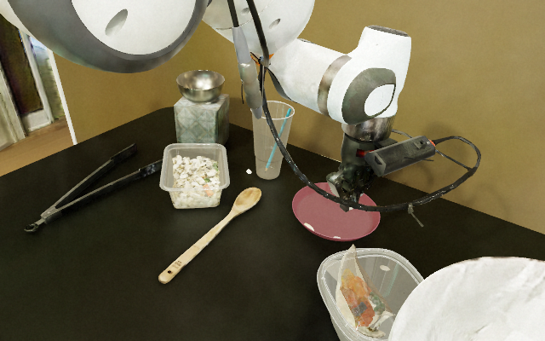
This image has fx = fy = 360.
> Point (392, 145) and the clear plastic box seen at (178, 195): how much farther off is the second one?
approximately 128 millimeters
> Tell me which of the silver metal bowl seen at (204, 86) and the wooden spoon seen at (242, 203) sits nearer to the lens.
the wooden spoon
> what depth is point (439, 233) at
approximately 756 millimeters
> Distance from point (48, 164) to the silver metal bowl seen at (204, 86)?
approximately 429 millimeters
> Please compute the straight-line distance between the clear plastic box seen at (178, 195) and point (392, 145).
approximately 423 millimeters
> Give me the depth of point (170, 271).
approximately 620 millimeters
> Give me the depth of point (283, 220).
approximately 757 millimeters
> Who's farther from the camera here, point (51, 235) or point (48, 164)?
point (48, 164)
